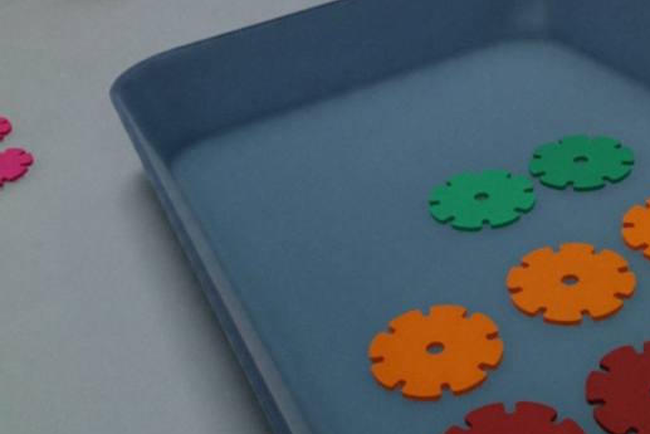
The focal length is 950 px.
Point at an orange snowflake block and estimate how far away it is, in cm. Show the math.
Position in the image: (567, 263)
Endpoints: (511, 295), (632, 272)
Size in the image = sqrt((632 - 511)^2 + (295 - 272)^2) = 123 px
Actual size ≈ 3.2 cm
Depth = focal length * actual size / size in the image = 950 * 3.2 / 123 = 24.7 cm
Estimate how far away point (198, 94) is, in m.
0.357
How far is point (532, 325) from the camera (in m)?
0.241
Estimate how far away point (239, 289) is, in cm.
27.2
